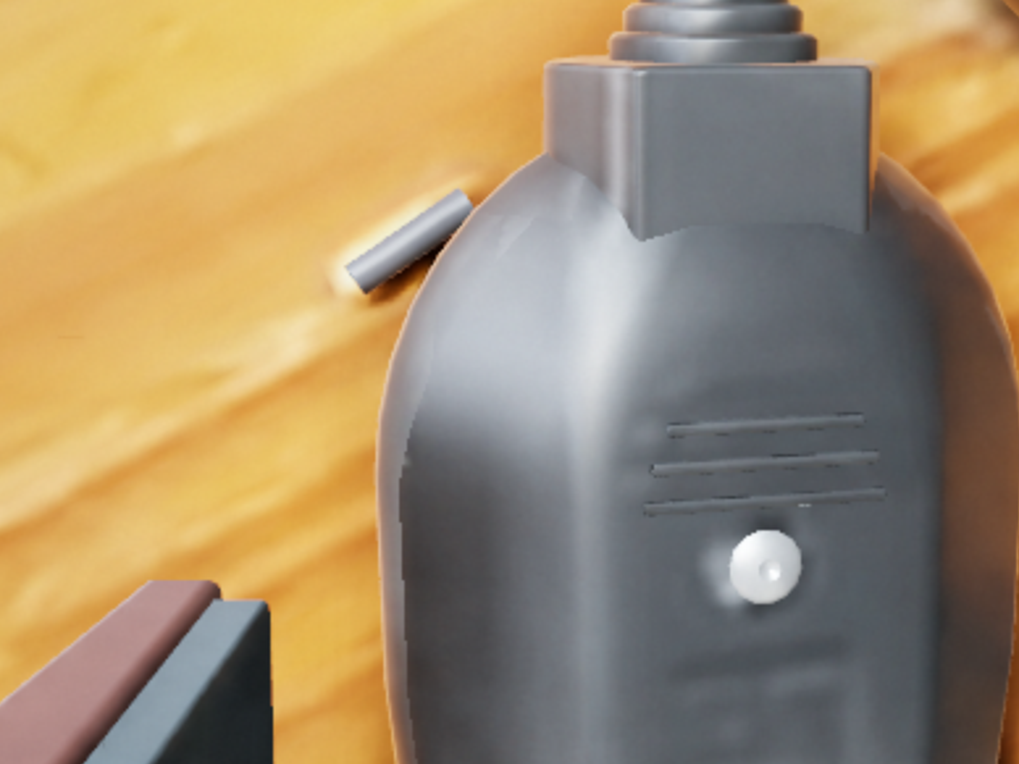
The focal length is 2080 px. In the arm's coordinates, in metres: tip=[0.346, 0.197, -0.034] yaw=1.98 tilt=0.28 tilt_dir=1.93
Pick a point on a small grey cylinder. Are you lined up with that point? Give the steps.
Small grey cylinder: at (376, 263)
Going straight down, the gripper lands at: (697, 697)
Error right in the picture ≈ -0.017 m
Error up in the picture ≈ 0.025 m
Picture right, in the arm's axes = (cos(yaw), sin(yaw)) = (cos(1.98), sin(1.98)) = (-0.398, 0.917)
Picture up, in the arm's axes = (-sin(yaw), cos(yaw)) = (-0.917, -0.398)
Move = error right × picture right + error up × picture up = -0.017 × (-0.398, 0.917) + 0.025 × (-0.917, -0.398) = (-0.016, -0.026) m
Target = tip + move = (0.346, 0.197) + (-0.016, -0.026) = (0.330, 0.171) m
Distance to move = √((-0.016)² + (-0.026)²) = 0.031 m
Lined up (within 0.02 m)? 0.031 ≥ 0.02, so no
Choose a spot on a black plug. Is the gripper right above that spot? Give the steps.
Black plug: at (652, 316)
Going straight down, the gripper lands at: (697, 697)
Error right in the picture ≈ -0.003 m
Error up in the picture ≈ 0.024 m
Picture right, in the arm's axes = (cos(yaw), sin(yaw)) = (cos(1.98), sin(1.98)) = (-0.398, 0.917)
Picture up, in the arm's axes = (-sin(yaw), cos(yaw)) = (-0.917, -0.398)
Move = error right × picture right + error up × picture up = -0.003 × (-0.398, 0.917) + 0.024 × (-0.917, -0.398) = (-0.021, -0.012) m
Target = tip + move = (0.346, 0.197) + (-0.021, -0.012) = (0.325, 0.185) m
Distance to move = √((-0.021)² + (-0.012)²) = 0.024 m
Lined up (within 0.02 m)? 0.024 ≥ 0.02, so no
